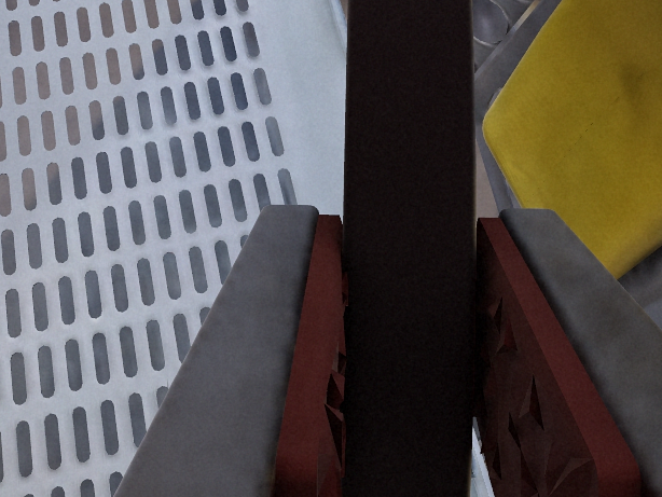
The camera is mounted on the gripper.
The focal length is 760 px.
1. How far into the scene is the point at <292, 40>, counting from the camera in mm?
343
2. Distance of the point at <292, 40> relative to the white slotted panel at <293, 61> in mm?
12
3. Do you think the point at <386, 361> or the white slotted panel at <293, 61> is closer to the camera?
point at <386, 361>
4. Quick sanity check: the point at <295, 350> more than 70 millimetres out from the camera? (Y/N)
N
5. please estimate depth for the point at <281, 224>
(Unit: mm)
67
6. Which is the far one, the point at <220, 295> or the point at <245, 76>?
point at <245, 76>
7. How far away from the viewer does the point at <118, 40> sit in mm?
344
